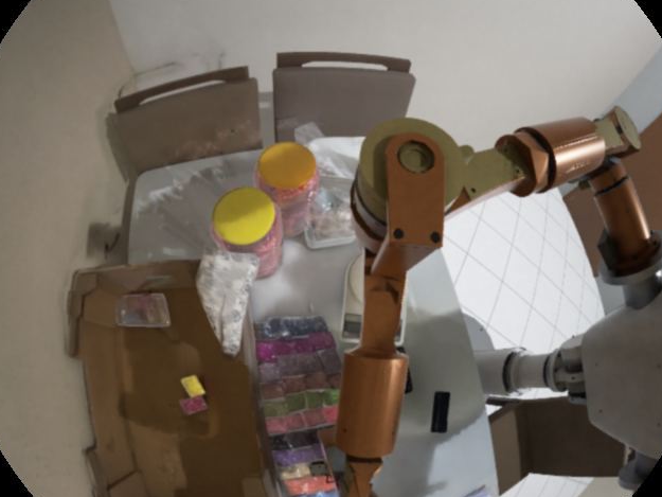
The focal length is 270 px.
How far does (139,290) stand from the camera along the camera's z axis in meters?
0.559

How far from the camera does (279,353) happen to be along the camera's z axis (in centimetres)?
55.1

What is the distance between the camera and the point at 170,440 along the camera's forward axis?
0.439 metres

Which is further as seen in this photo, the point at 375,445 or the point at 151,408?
the point at 151,408

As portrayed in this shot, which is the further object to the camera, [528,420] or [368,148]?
[528,420]

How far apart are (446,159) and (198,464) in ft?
2.390

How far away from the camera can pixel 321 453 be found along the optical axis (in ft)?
1.567

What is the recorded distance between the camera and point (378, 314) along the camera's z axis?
22.5 cm

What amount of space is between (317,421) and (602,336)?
609 mm

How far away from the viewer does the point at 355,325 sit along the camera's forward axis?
1.936ft

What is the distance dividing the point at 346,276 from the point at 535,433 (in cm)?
118.1

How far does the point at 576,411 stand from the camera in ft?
1.969

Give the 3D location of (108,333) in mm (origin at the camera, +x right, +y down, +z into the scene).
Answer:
(-554, 212, 485)

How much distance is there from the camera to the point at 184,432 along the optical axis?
0.455 meters

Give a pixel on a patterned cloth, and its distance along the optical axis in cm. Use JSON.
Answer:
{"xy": [213, 283], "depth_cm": 43.0}

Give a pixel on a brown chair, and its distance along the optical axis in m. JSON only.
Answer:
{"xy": [195, 112], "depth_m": 0.617}

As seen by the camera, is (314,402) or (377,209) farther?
(314,402)

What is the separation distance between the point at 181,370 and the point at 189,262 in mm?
274

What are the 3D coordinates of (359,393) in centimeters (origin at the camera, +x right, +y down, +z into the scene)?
(2.3, 11.8, 19.6)
